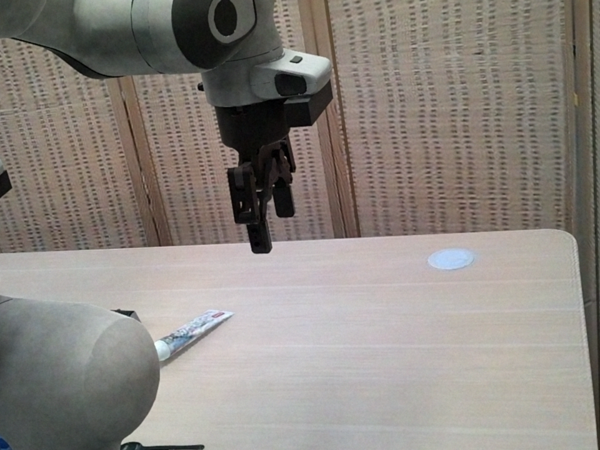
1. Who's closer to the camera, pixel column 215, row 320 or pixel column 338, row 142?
In this photo, of pixel column 215, row 320 and pixel column 338, row 142, the one closer to the camera is pixel column 215, row 320.
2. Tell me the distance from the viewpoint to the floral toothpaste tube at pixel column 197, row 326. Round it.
From the viewpoint of this photo, the floral toothpaste tube at pixel column 197, row 326 is 1.4 m away.
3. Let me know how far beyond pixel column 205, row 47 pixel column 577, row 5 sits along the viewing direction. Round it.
Behind pixel column 205, row 47, at a greater camera distance, sits pixel column 577, row 5, by 0.8 m.
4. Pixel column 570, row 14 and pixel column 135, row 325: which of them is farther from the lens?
Between pixel column 570, row 14 and pixel column 135, row 325, the more distant from the lens is pixel column 570, row 14.
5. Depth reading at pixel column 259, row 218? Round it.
The camera depth at pixel column 259, row 218 is 0.9 m.
